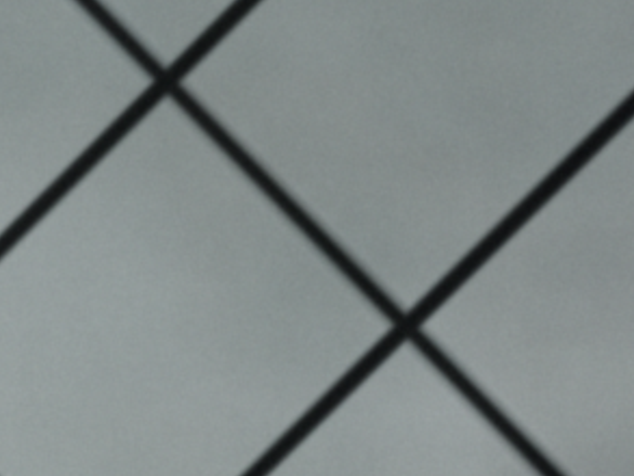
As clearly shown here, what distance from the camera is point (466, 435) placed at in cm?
18.3

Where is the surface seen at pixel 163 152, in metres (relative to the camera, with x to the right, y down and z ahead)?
(-0.017, -0.010, 0.182)

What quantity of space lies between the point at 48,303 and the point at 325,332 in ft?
0.103

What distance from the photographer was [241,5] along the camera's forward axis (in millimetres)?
182

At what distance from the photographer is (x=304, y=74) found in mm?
183

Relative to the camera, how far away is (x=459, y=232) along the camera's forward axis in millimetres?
183

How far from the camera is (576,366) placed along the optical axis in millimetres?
183

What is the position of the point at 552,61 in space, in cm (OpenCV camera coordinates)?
(2.6, -2.0, 18.4)

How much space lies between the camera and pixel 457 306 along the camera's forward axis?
0.183m

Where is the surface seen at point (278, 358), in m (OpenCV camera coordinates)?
(-0.004, 0.013, 0.182)

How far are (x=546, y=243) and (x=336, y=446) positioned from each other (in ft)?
0.107

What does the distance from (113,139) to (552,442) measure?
6.0cm

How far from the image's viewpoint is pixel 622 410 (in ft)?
0.601

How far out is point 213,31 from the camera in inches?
7.17

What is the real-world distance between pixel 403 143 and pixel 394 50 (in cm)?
1.0

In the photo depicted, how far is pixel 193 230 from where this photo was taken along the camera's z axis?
0.182 meters
